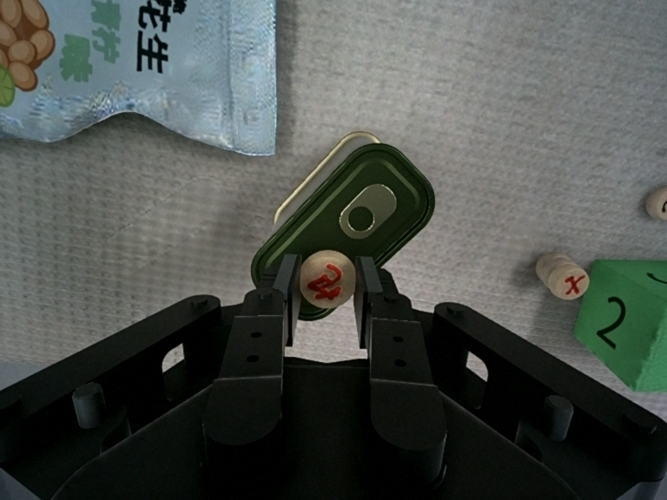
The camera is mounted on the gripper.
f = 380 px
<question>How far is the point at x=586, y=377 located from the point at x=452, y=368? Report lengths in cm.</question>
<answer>about 3 centimeters</answer>
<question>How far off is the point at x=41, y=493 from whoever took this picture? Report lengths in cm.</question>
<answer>about 6 centimeters</answer>
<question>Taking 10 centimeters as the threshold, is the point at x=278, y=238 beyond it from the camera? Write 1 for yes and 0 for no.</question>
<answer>1</answer>
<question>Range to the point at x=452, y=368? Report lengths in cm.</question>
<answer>about 11 centimeters</answer>
